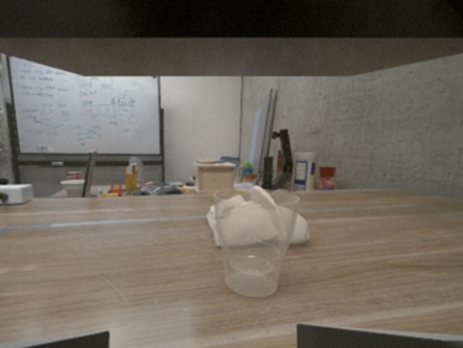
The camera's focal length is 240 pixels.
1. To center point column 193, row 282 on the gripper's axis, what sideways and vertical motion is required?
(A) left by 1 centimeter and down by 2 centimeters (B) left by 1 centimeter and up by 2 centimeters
A
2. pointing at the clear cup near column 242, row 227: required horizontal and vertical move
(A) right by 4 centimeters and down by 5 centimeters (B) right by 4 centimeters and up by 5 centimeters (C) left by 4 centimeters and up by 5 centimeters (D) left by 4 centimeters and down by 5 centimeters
B
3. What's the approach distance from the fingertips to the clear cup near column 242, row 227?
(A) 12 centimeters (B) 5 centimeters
A
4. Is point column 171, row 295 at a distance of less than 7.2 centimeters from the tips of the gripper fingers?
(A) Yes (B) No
B
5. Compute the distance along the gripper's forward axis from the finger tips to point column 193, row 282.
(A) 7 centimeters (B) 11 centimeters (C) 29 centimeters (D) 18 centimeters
D
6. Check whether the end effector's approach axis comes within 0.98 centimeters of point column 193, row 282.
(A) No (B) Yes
A
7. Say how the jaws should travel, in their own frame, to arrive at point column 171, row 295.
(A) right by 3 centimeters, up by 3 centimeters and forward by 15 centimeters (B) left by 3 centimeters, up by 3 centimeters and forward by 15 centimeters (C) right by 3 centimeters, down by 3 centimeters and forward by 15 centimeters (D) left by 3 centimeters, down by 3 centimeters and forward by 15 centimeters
D
